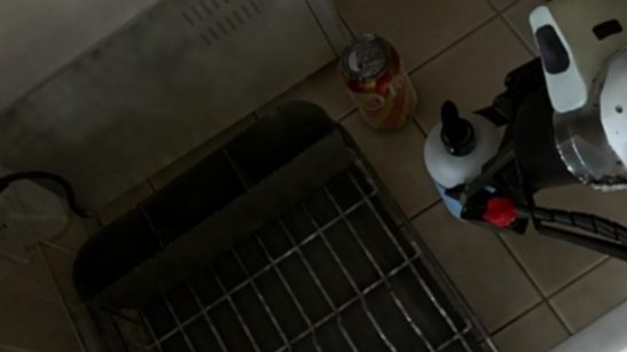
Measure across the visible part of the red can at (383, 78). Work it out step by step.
True size: about 6.3 cm
Edges: (350, 95), (404, 68)
Apparent size = sqrt((404 - 350)^2 + (95 - 68)^2) = 60 px
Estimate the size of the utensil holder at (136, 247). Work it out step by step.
True size: about 30.9 cm
Edges: (79, 298), (333, 122)
Apparent size = sqrt((333 - 79)^2 + (298 - 122)^2) = 309 px
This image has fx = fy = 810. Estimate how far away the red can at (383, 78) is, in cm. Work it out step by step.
Depth = focal length * true size / apparent size = 810 * 6.3 / 60 = 85.0 cm
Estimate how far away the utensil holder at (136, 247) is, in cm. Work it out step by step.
Depth = focal length * true size / apparent size = 810 * 30.9 / 309 = 81.0 cm
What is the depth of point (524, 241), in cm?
86.4
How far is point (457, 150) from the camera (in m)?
0.600
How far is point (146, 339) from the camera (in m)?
0.929
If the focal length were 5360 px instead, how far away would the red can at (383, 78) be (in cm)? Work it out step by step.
Depth = focal length * true size / apparent size = 5360 * 6.3 / 60 = 562.8 cm
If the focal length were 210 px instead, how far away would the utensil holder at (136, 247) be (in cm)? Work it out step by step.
Depth = focal length * true size / apparent size = 210 * 30.9 / 309 = 21.0 cm
